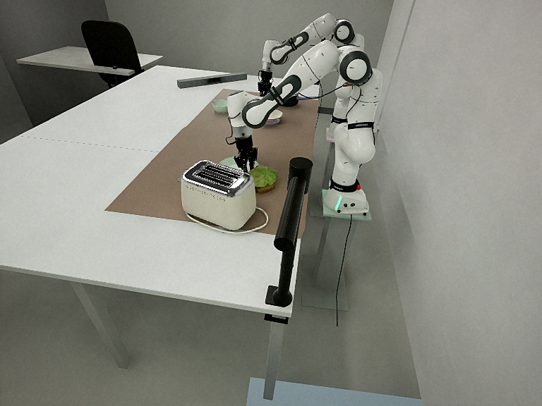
**Question:** In three-dimensional space, how far apart are the green lettuce leaf near (267, 174) and the spot at pixel (332, 168), in feet? Just the number.
**Answer:** 3.4

**Question:** Range to the spot at pixel (327, 23), in feet? Just the number.
**Answer:** 5.6

**Question:** What's the distance to the green lettuce leaf near (267, 174) from the camera position, in feet? Just the number.
**Answer:** 4.4

**Question:** So how far away from us is the spot at pixel (332, 168) in this picture, in feet? Just the number.
**Answer:** 7.3

**Question:** Looking at this photo, what's the depth of the cream toaster near (216, 199), in feet? Just the number.
**Answer:** 3.4

